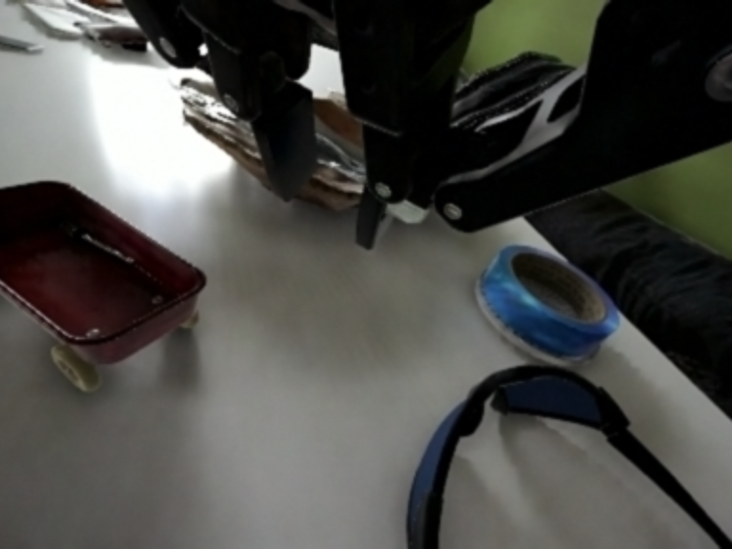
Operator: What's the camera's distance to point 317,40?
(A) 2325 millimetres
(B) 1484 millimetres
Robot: (B)
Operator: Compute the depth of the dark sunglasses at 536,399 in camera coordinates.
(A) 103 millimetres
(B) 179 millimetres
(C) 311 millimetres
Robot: (B)
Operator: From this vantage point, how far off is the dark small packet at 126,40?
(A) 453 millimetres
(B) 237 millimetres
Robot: (A)
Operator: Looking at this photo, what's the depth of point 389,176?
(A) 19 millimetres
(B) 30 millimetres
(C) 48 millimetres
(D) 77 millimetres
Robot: (D)
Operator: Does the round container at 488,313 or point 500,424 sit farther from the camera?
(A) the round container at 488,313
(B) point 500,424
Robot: (A)
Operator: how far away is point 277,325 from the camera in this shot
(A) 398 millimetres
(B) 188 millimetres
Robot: (B)
